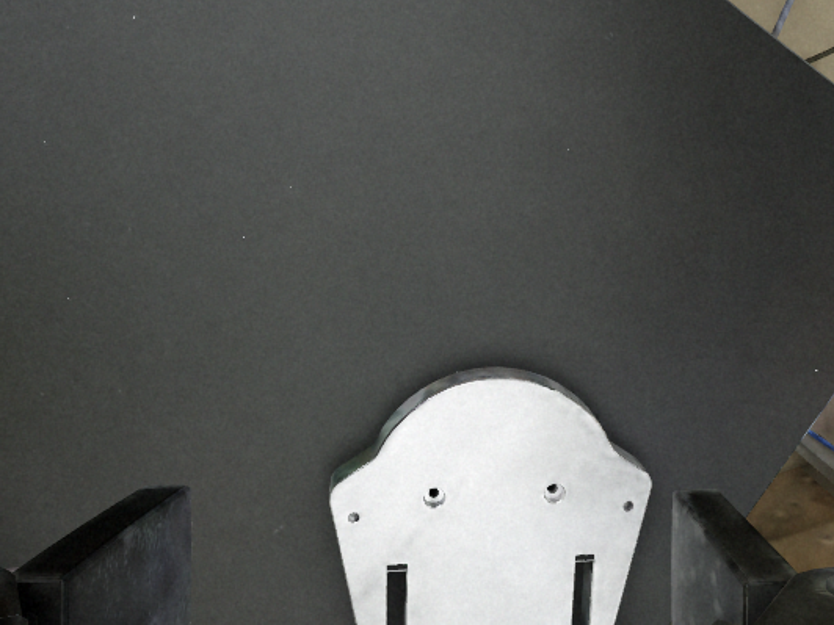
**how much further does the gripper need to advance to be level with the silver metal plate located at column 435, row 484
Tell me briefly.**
Around 34.2 cm to go.

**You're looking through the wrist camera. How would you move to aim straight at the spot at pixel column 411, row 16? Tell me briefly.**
Just 3.8 cm to the left and 17.1 cm up.

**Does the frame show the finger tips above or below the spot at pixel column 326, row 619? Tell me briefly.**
The finger tips appear above the spot at pixel column 326, row 619 in the frame.

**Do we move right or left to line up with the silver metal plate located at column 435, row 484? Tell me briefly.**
Left, judging by the image.

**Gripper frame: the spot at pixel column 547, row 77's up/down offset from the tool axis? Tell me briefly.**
14.2 cm up in the wrist view.

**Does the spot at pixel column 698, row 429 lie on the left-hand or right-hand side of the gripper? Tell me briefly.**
I'd say right.

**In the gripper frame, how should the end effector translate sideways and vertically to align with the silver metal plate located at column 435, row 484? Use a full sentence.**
Move the gripper 2.8 cm to the left and 8.8 cm down.

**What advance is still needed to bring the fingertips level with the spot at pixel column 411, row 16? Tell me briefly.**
Something like 30.9 cm.

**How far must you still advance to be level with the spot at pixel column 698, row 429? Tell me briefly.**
38.3 cm along the approach axis.

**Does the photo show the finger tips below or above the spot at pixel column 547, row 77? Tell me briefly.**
In the photo, the finger tips are below the spot at pixel column 547, row 77.

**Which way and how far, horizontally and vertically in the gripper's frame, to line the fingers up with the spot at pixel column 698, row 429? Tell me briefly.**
Shift 13.3 cm to the right and 6.6 cm down.

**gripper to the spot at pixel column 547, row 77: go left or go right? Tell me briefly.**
Right, no doubt.

